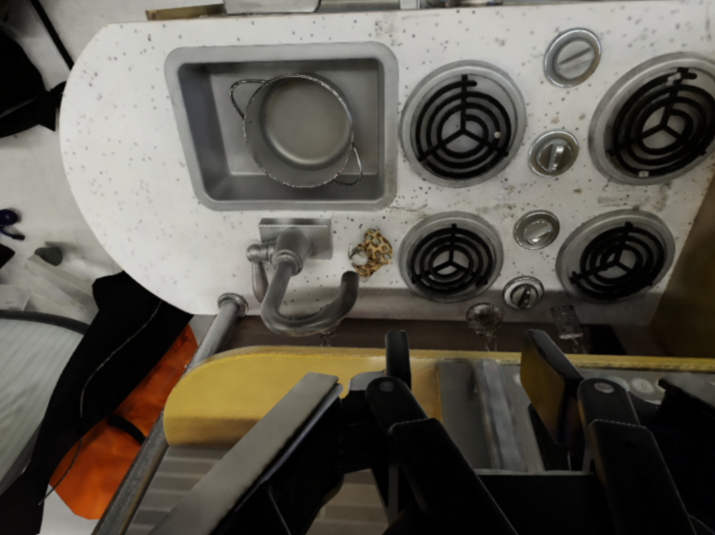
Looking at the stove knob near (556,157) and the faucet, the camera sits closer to the faucet.
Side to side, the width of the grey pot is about 131 mm.
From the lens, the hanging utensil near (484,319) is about 547 mm away.
